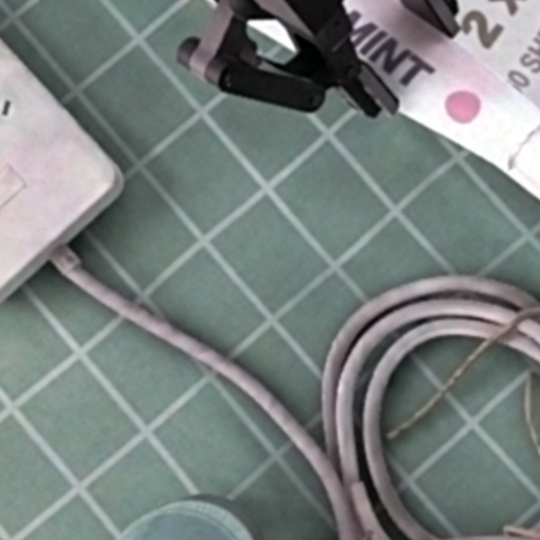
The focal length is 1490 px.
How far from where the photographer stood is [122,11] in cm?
70.8

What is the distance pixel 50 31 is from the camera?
710 millimetres

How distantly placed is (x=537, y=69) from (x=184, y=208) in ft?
0.577

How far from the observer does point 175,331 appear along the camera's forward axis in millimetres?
684

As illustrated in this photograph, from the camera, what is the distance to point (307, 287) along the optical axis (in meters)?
0.690

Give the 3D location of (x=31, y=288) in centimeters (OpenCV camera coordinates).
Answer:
(-11.1, 0.8, 69.9)

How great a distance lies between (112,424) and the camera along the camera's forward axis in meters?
0.690

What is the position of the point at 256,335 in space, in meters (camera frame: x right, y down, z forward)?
(-0.006, 0.030, 0.690)

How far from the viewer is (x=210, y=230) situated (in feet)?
2.282

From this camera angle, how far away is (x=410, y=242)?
2.260 feet

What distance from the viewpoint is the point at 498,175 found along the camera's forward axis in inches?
27.13
